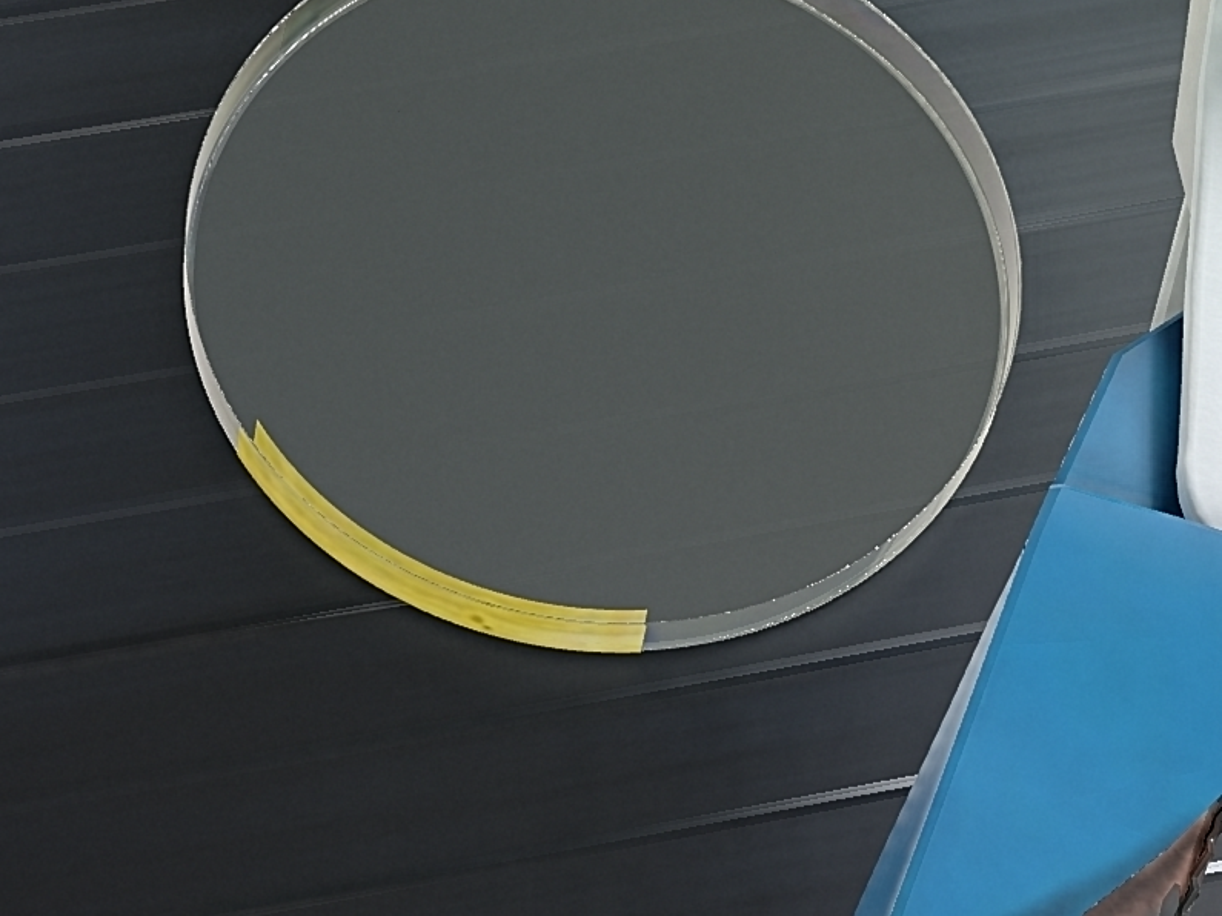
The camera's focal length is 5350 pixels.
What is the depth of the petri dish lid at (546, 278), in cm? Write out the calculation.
Real span ~ 9.3 cm
Endpoints: (184, 278), (1021, 278)
Span in the image = 1021 - 184 = 837 px
Distance = focal length * real span / span in the image = 5350 * 9.3 / 837 = 59.4 cm
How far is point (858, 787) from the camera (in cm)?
56.0
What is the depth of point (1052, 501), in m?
0.400
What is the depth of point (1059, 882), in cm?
39.4
